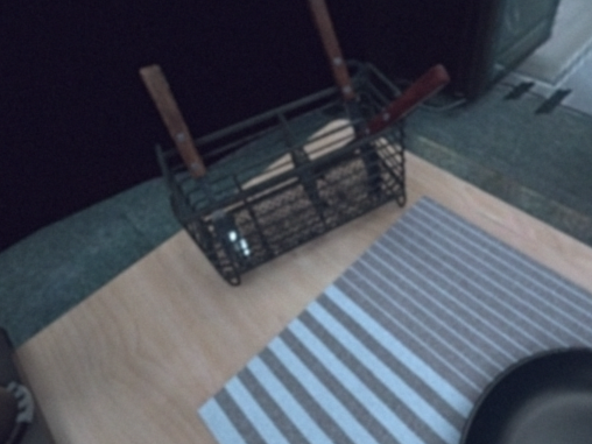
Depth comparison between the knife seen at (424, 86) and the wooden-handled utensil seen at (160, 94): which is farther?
wooden-handled utensil
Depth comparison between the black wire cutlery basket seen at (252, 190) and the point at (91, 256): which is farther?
point at (91, 256)
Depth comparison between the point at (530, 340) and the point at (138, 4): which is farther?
point at (138, 4)
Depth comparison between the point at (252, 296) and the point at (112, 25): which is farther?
point at (112, 25)
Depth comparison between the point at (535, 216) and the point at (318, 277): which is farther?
point at (535, 216)
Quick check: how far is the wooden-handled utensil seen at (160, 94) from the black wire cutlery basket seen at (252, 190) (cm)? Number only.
11.2
